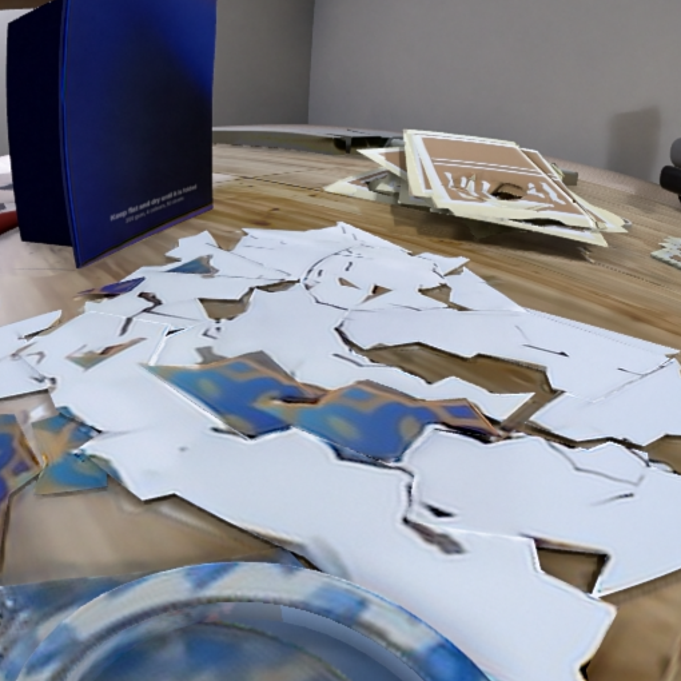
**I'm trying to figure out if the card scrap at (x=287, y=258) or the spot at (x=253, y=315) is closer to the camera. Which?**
the spot at (x=253, y=315)

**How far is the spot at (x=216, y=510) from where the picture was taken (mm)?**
108 mm

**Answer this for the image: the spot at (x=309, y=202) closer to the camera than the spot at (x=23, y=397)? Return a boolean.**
false

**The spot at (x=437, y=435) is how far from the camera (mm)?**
139 mm

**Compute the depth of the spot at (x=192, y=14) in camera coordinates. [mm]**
296 mm

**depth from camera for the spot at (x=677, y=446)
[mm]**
131 mm

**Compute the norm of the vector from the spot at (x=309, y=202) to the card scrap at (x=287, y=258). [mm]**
202 mm

